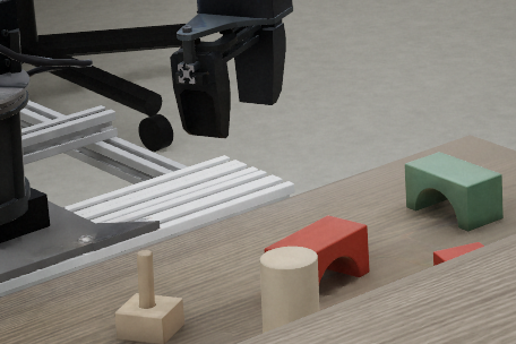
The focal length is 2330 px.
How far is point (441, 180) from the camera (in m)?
1.455
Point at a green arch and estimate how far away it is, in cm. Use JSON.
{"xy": [445, 181], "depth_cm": 145.2}
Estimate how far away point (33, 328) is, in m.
1.353
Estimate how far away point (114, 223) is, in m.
1.501
